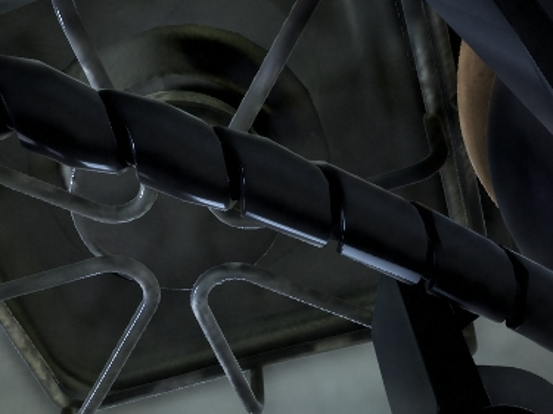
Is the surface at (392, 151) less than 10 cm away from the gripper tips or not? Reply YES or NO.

NO.

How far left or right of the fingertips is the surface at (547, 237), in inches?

It's 3.6 in to the right.

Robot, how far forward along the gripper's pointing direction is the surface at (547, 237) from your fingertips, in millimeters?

34 mm.

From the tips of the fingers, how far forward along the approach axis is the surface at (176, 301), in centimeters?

16.1 cm more.

